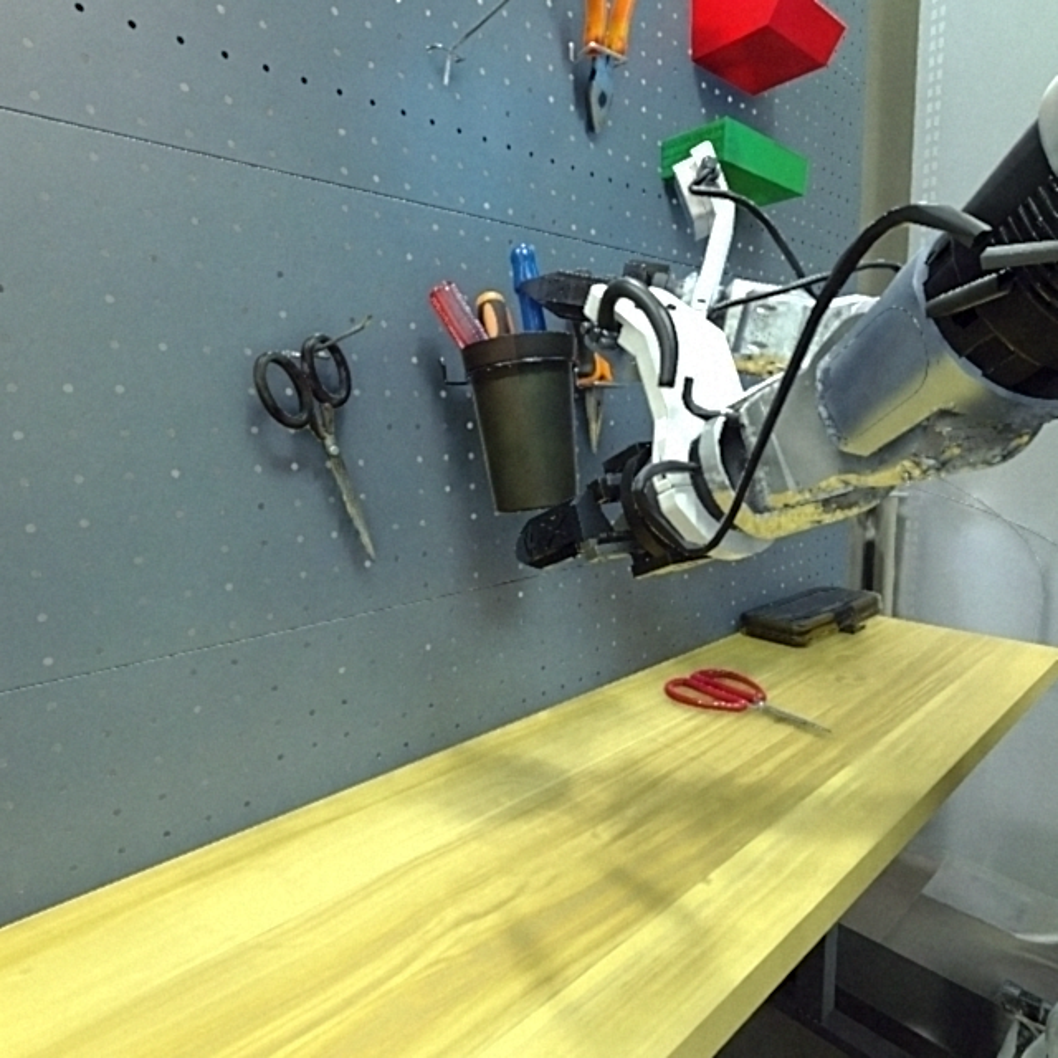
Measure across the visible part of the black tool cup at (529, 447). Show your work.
Actual span ≈ 10.1 cm
Opposite edges: (519, 363), (538, 510)
Apparent span = sqrt((538 - 519)^2 + (510 - 363)^2) = 148 px
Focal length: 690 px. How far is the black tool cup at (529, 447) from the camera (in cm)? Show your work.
Depth = focal length * actual span / apparent span = 690 * 10.1 / 148 = 47.1 cm
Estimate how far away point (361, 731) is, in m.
0.521
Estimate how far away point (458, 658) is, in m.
0.577
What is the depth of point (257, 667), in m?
0.464
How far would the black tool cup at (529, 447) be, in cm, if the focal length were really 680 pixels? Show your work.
Depth = focal length * actual span / apparent span = 680 * 10.1 / 148 = 46.4 cm
